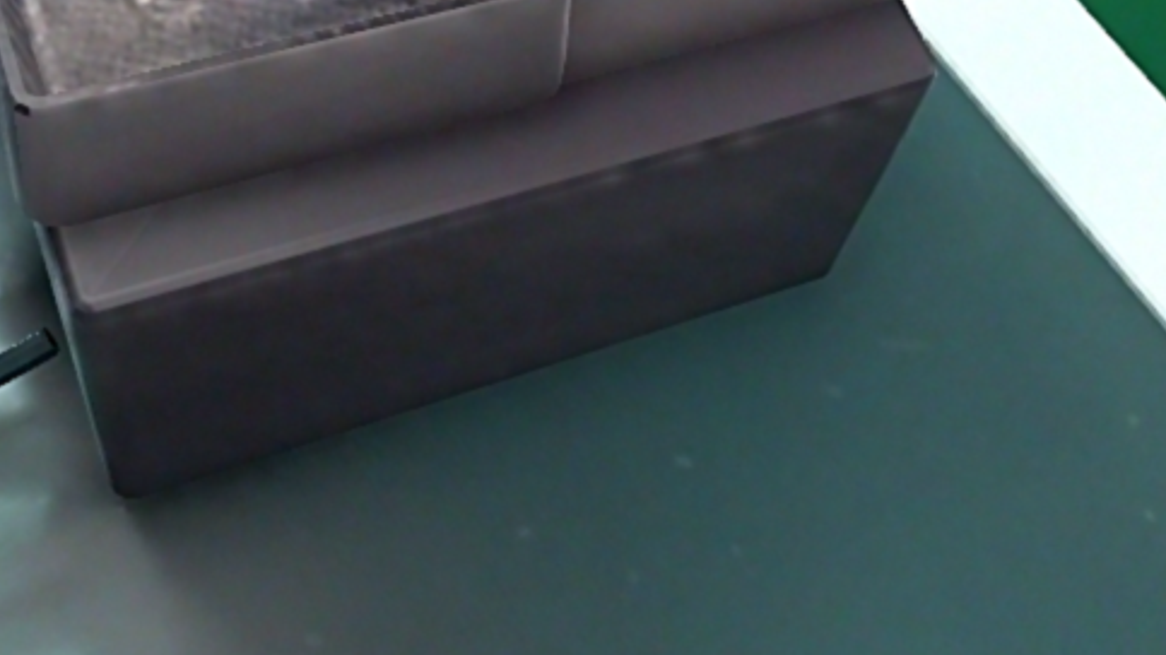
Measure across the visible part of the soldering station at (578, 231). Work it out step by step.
Physical size ≈ 13.5 cm
Edges: (74, 363), (898, 148)
Size in the image = √((898 − 74)² + (363 − 148)²) = 852 px
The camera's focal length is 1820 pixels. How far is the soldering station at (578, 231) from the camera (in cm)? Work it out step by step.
Distance from the camera = focal length × physical size / size in the image = 1820 × 13.5 / 852 = 28.8 cm
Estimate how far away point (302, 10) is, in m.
0.25
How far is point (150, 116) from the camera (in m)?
0.24
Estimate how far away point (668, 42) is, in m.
0.28
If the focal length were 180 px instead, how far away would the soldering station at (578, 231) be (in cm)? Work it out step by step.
Distance from the camera = focal length × physical size / size in the image = 180 × 13.5 / 852 = 2.9 cm
